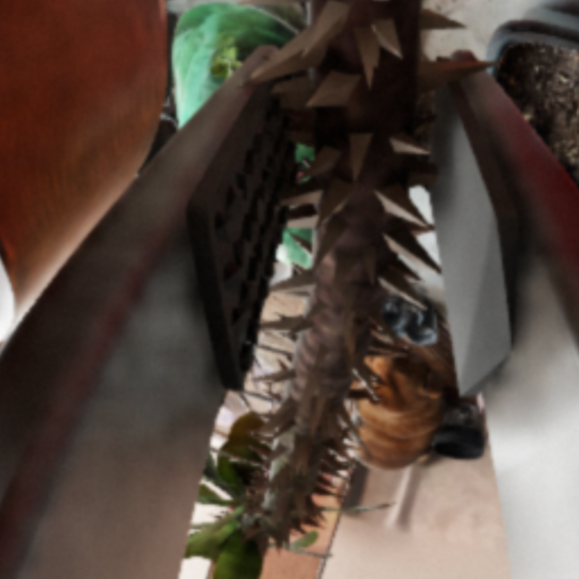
the spot at (360, 98) camera depth (centimetres): 6.2
est. distance the spot at (510, 148) to the thorny branch seen at (344, 93) (centimetres): 2.2
less depth (the spot at (383, 204) vs the spot at (5, 184)): spot at (383, 204)
distance camera to the thorny branch seen at (344, 93) (centimetres): 6.0
